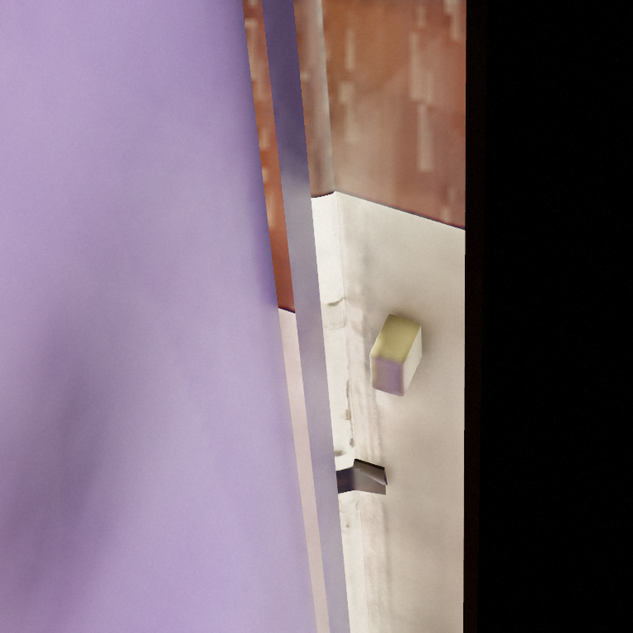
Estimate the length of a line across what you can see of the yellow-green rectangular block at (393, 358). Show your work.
Actual span ≈ 2.7 cm
Edge pixels: (380, 390), (411, 320)
Apparent span = √((411 − 380)² + (390 − 320)²) = 77 px
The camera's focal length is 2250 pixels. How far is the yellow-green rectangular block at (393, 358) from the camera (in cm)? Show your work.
Depth = focal length × actual span / apparent span = 2250 × 2.7 / 77 = 78.9 cm
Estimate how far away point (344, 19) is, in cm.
63.6
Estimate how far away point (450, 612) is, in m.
0.931
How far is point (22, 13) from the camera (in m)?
0.445
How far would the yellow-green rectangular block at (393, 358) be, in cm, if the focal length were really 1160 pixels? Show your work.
Depth = focal length × actual span / apparent span = 1160 × 2.7 / 77 = 40.7 cm
